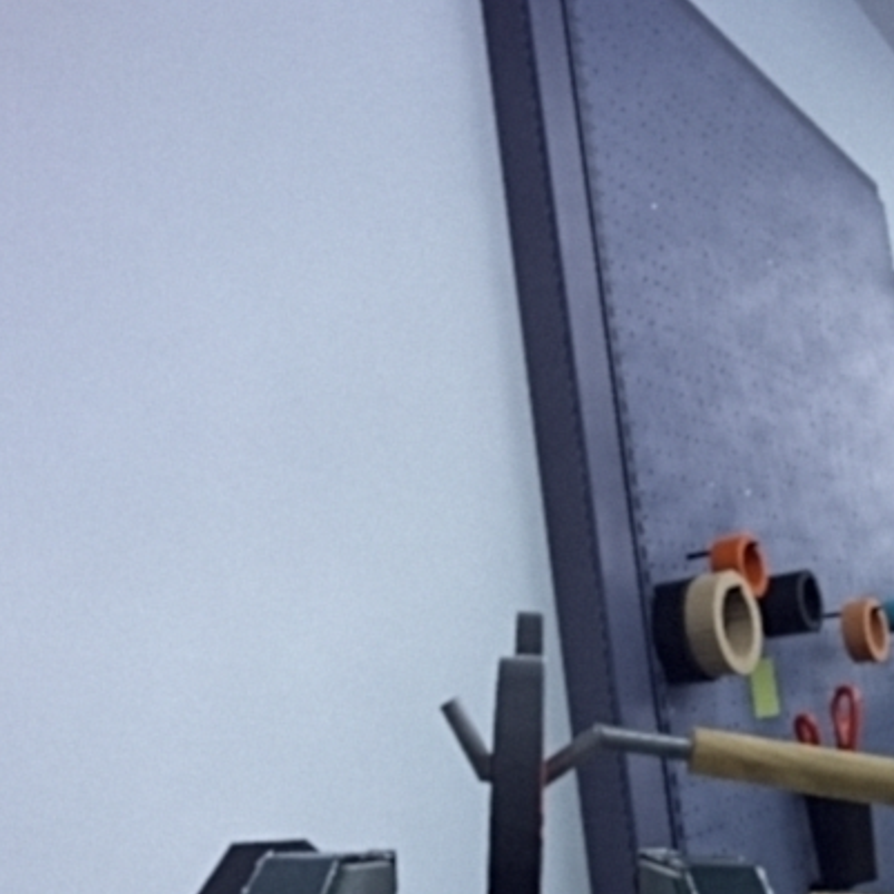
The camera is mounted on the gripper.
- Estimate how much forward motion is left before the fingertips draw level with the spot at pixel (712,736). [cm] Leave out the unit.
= 5.8
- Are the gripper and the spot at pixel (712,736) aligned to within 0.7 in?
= No.
